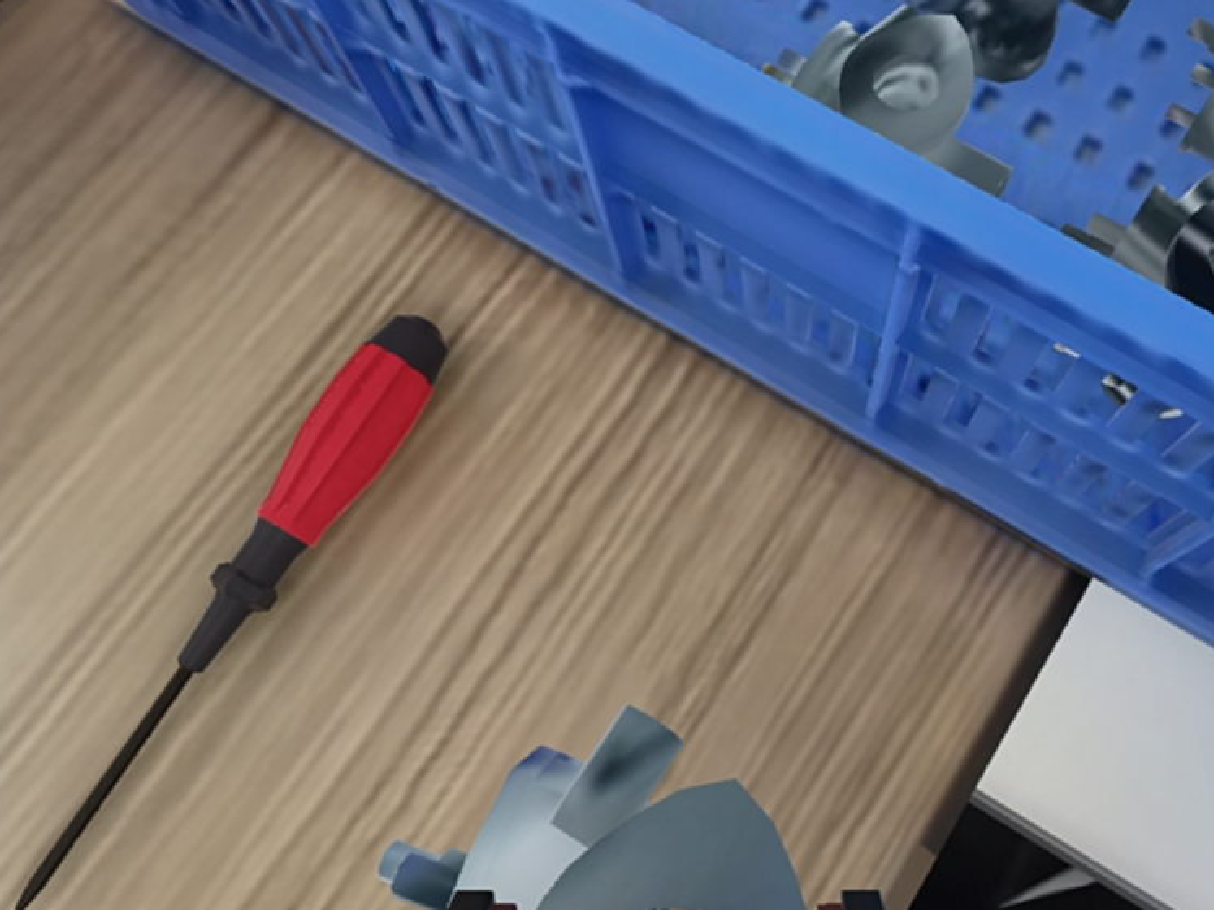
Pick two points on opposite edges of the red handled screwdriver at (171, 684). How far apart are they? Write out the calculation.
True span ≈ 19.9 cm
Opposite edges: (19, 897), (430, 322)
Apparent span = √((430 - 19)² + (897 - 322)²) = 707 px
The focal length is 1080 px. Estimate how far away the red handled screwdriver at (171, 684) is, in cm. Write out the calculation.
Depth = focal length × true span / apparent span = 1080 × 19.9 / 707 = 30.4 cm
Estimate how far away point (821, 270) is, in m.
0.280
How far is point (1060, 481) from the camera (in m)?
0.311
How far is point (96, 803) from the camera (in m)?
0.304
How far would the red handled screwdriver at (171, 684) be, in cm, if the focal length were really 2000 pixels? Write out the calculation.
Depth = focal length × true span / apparent span = 2000 × 19.9 / 707 = 56.3 cm
